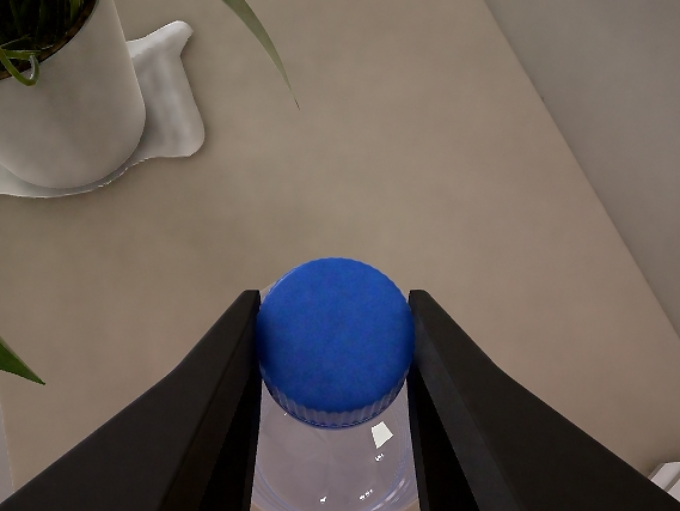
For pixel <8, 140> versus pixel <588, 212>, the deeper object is pixel <588, 212>.
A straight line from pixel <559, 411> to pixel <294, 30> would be 278 millimeters long.
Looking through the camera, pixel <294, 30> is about 386 millimeters away.
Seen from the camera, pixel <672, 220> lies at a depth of 294 millimeters.
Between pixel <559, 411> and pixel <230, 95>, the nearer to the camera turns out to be pixel <559, 411>.
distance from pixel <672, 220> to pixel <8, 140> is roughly 321 millimeters
